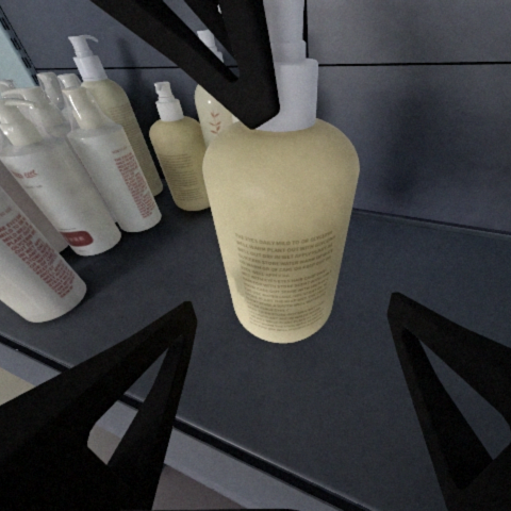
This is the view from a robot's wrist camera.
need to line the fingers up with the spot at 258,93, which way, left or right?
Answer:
left
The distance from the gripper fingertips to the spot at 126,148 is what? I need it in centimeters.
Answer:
32.2
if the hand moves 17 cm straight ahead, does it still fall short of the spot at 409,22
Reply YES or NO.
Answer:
YES
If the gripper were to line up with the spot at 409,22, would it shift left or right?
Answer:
right
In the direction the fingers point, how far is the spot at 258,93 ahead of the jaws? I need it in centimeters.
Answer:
1.5
